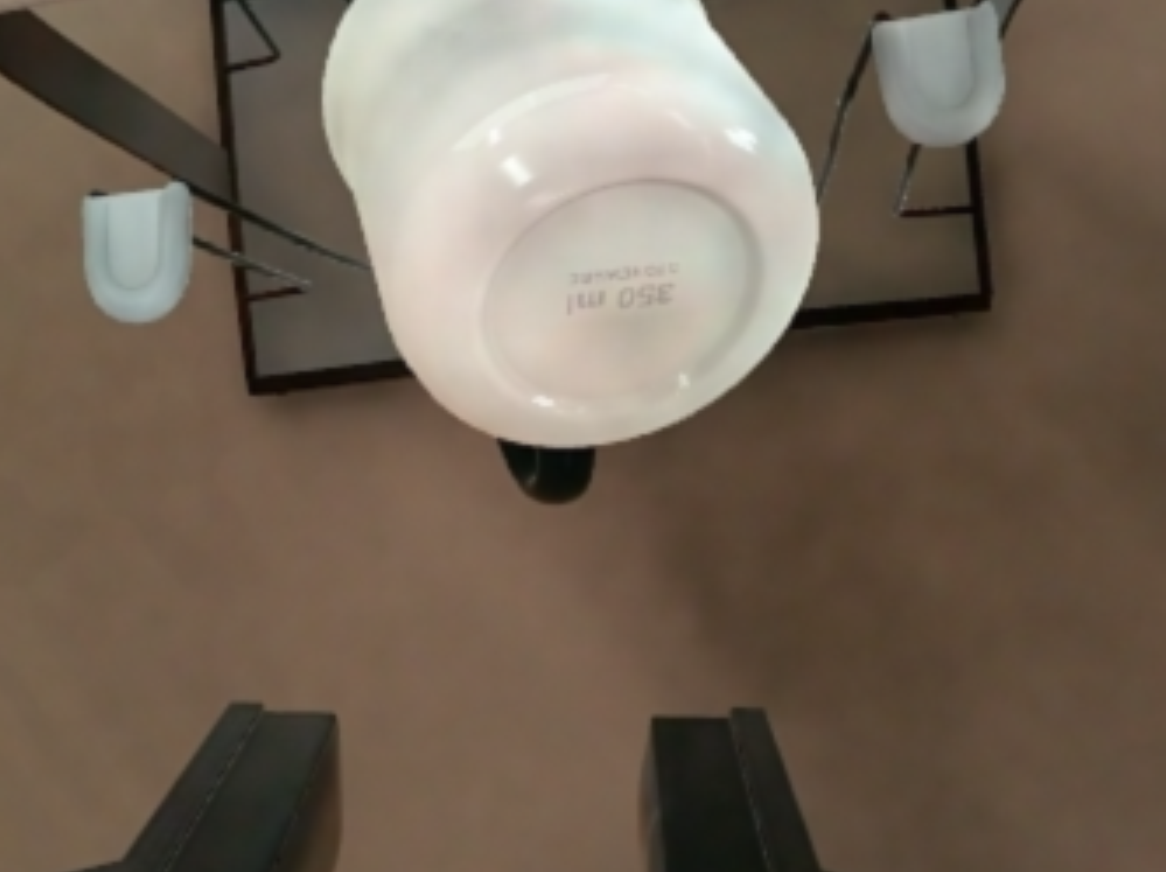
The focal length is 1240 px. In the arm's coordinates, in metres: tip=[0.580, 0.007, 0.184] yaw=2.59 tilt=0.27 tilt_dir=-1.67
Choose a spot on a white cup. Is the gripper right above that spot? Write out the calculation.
White cup: at (533, 187)
Going straight down, the gripper lands at: (630, 620)
Gap right in the image ≈ -0.003 m
Gap up in the image ≈ 0.091 m
Image right, in the arm's axes = (cos(yaw), sin(yaw)) = (cos(2.59), sin(2.59)) = (-0.852, 0.524)
Image up, in the arm's axes = (-sin(yaw), cos(yaw)) = (-0.524, -0.852)
Move = gap right · image right + gap up · image up = -0.003 · (-0.852, 0.524) + 0.091 · (-0.524, -0.852) = (-0.045, -0.079) m
Goal = tip + move = (0.580, 0.007) + (-0.045, -0.079) = (0.535, -0.072) m
Length of the move = √((-0.045)² + (-0.079)²) = 0.091 m
Lined up (within 0.02 m)? 0.091 ≥ 0.02, so no
